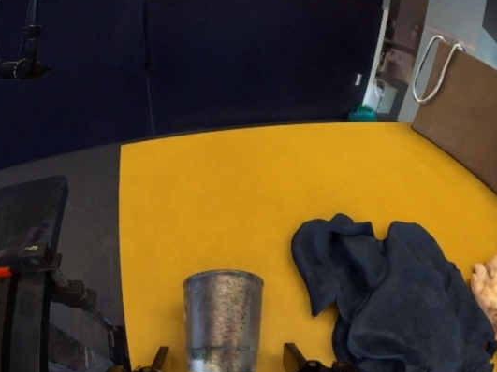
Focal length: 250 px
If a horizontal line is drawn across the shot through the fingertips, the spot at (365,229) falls above it.
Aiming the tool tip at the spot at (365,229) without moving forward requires 16.3 centimeters right and 9.6 centimeters up.
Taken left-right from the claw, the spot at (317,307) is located 8.2 centimeters right.
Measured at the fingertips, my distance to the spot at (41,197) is 32.0 centimeters.
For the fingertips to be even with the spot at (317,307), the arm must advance 1.2 centimeters.
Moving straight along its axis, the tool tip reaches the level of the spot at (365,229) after 6.0 centimeters.
